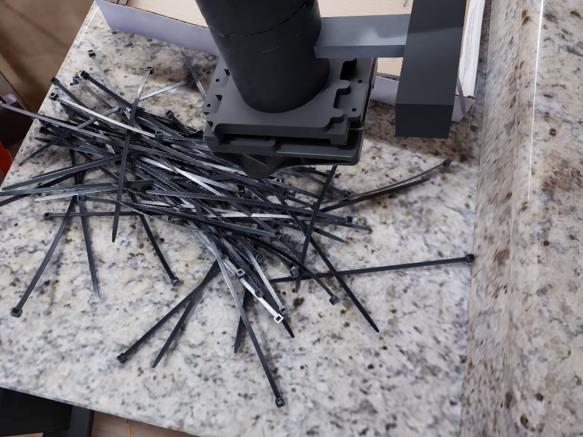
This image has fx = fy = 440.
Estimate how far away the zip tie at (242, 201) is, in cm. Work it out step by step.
Physical size ≈ 15.6 cm
Edge pixels: (150, 190), (313, 211)
Apparent size = √((313 - 150)² + (211 - 190)²) = 164 px
Depth = focal length · physical size / apparent size = 440 · 15.6 / 164 = 41.9 cm
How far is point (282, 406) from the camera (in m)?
0.374
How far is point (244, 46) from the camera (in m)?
0.209
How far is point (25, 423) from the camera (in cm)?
85.1
